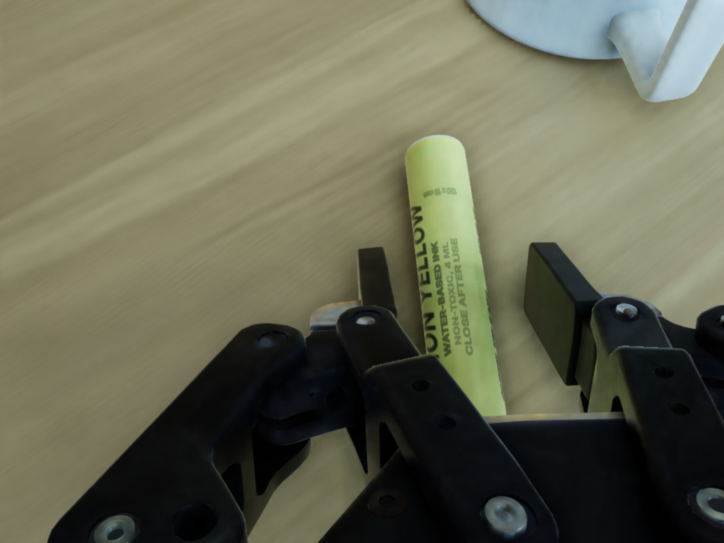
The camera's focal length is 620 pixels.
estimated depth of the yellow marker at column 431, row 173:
0.18m
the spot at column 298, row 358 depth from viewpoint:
0.12m
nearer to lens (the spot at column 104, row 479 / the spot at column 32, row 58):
the spot at column 104, row 479
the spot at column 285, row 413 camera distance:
0.12m
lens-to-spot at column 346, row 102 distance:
0.21m
